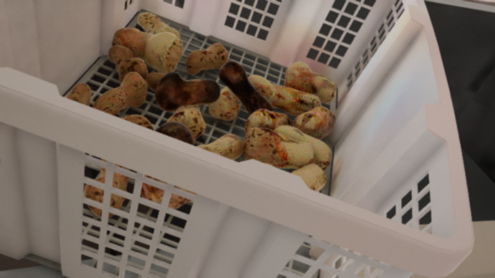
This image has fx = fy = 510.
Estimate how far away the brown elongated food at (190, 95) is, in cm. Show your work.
True span ≈ 6.0 cm
Endpoints: (156, 88), (216, 101)
Apparent span = √((216 − 156)² + (101 − 88)²) = 61 px
Depth = focal length × true span / apparent span = 510 × 6.0 / 61 = 50.2 cm
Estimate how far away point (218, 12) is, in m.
0.663
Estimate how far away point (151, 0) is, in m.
0.669
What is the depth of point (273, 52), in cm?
67.2
